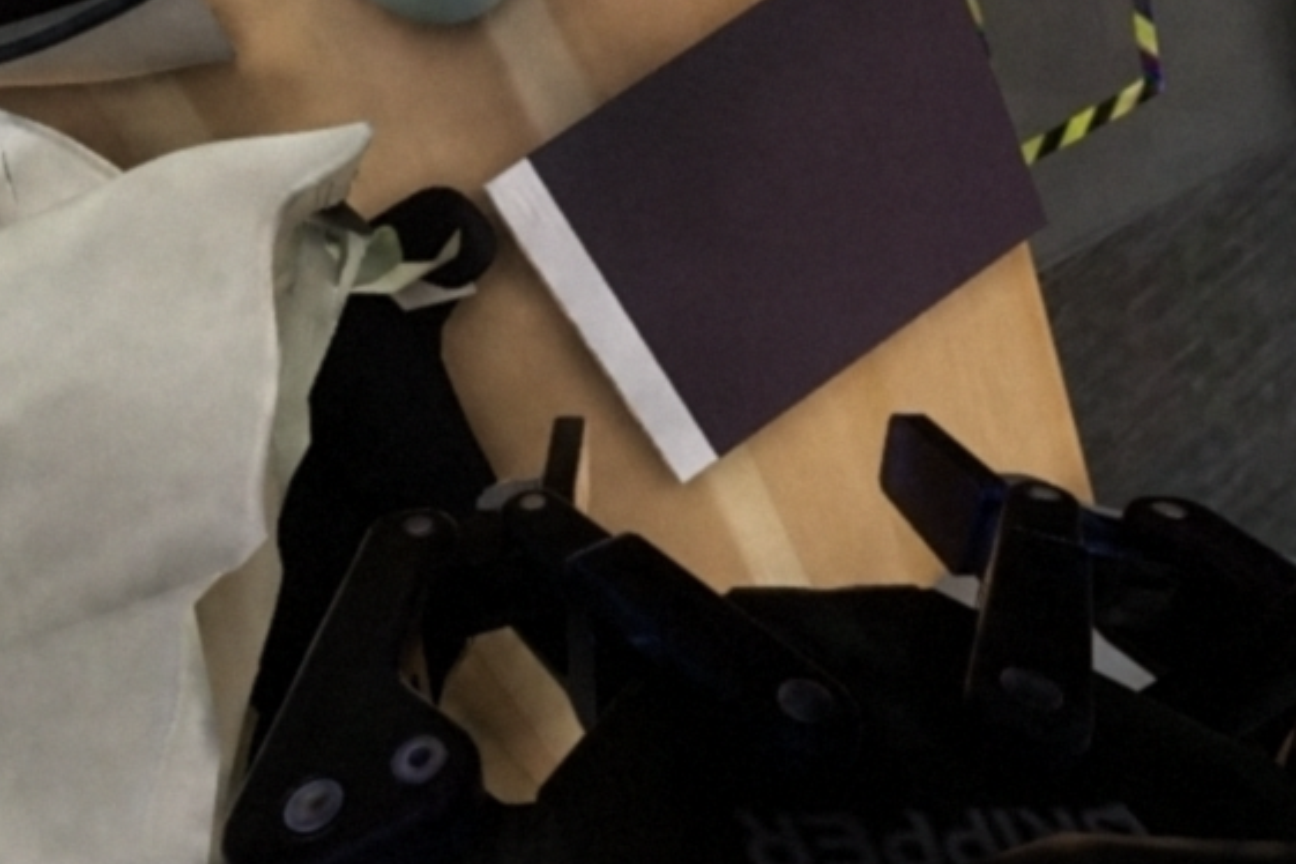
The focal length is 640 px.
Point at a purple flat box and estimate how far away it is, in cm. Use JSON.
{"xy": [742, 211], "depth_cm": 26.4}
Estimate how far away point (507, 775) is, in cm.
27.1
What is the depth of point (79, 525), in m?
0.100
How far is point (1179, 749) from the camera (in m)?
0.072
